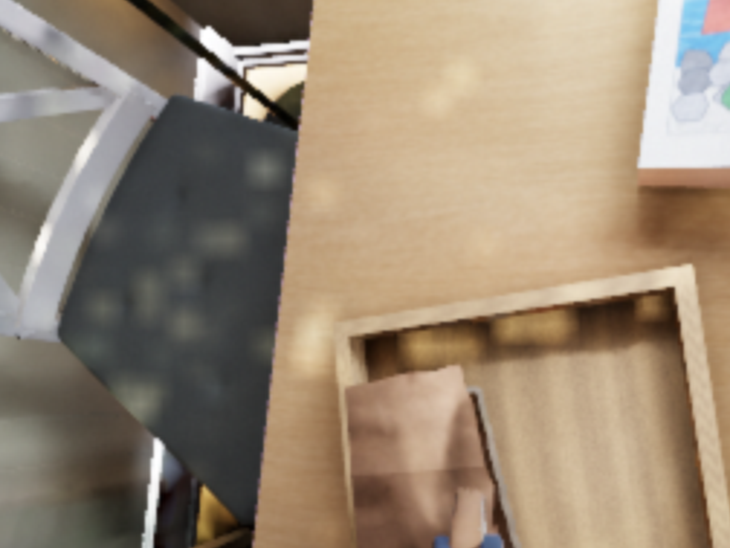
Judge whether point (569, 514) lies more than 11 centimeters away from the camera. Write 1 for yes and 0 for no.

1

Along the optical axis, what's the offset from point (673, 33) to point (502, 73)?

5.8 centimeters

Depth-wise, which is further back, point (270, 491) or the wooden tray wall located at (548, 297)?

point (270, 491)

Which is the closer of the two, point (566, 508) or point (221, 175)?

point (566, 508)

How far does point (166, 416) lie from the point of view of this shot?

66.2 centimeters

